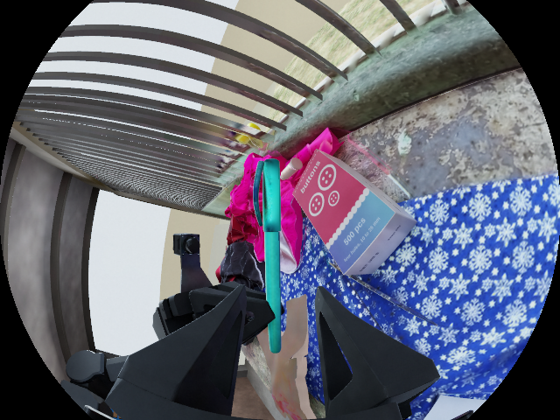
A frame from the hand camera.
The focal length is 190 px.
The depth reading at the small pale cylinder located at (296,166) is 383 mm.
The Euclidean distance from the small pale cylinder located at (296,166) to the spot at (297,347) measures 350 mm.
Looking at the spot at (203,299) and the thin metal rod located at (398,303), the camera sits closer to the spot at (203,299).
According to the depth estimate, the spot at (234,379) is 68 mm from the camera.
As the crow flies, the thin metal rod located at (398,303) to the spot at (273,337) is 148 mm.
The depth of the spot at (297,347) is 289 mm.
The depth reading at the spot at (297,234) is 370 mm.
